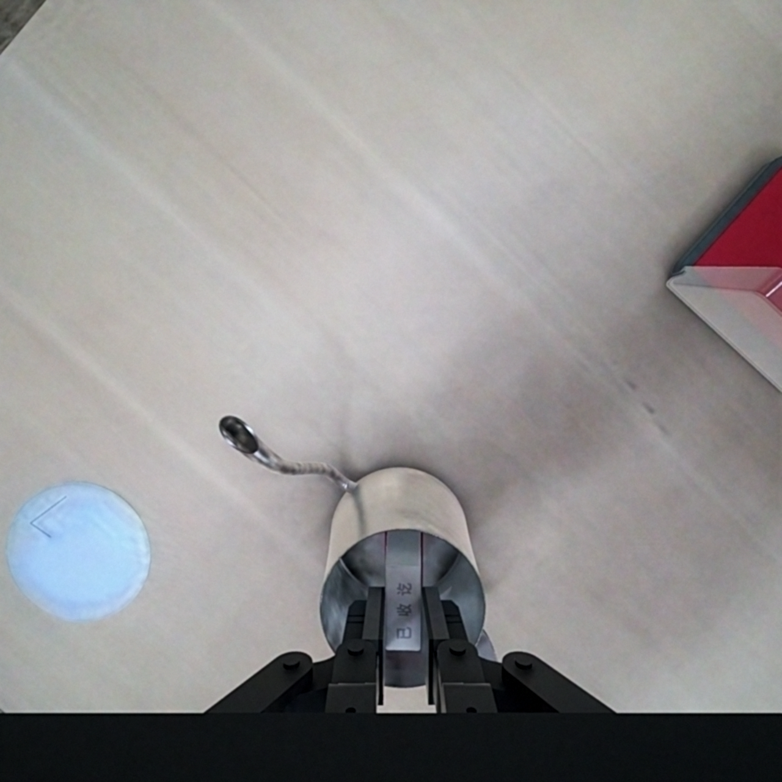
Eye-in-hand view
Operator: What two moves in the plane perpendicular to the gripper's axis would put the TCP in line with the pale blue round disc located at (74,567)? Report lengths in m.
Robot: left by 0.177 metres and down by 0.016 metres
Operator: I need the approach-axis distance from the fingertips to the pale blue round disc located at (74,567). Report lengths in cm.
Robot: roughly 7.7 centimetres
